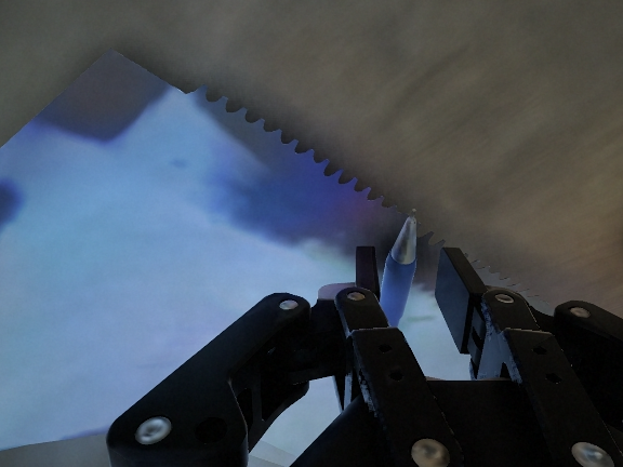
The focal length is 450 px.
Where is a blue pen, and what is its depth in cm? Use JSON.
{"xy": [398, 256], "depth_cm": 16.2}
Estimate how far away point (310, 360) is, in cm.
12.0
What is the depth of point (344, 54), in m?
0.136
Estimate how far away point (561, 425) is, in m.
0.076
